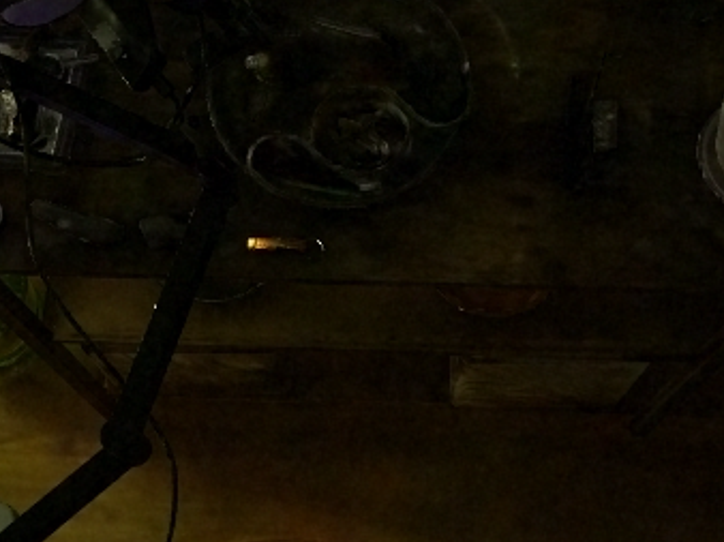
further back: the point at x=78, y=37 or the point at x=255, y=380 ... the point at x=255, y=380
further back: the oval tray near x=356, y=86 or the point at x=153, y=371 ... the oval tray near x=356, y=86
further back: the point at x=495, y=375 or the point at x=592, y=136 ... the point at x=495, y=375
further back: the point at x=455, y=121 or the point at x=16, y=76 ... the point at x=455, y=121
3D distance between the point at x=255, y=380 and the oval tray near x=356, y=86 ... 64.3 centimetres
